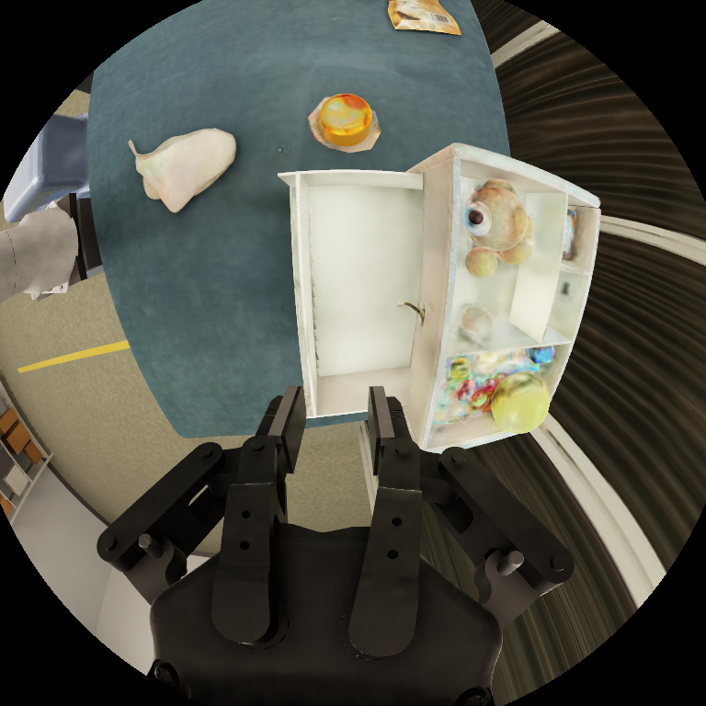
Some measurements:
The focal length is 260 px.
1. Between the orange jelly located at (342, 129) and the pale cloth located at (200, 157), what's the distance? A rough figure will do.
18 cm.
2. I'm wondering how far the brown toy bear located at (515, 240) is from the yellow ball located at (524, 395). A rough figure will do.
11 cm.
3. Let me know the depth of the orange jelly located at (342, 129). A rough figure will do.
24 cm.
4. Work out how far the spot at pixel (299, 420) is from the spot at pixel (442, 237). A rough figure will do.
12 cm.
5. camera to the yellow ball located at (524, 395) distance pls
A rough figure will do.
16 cm.
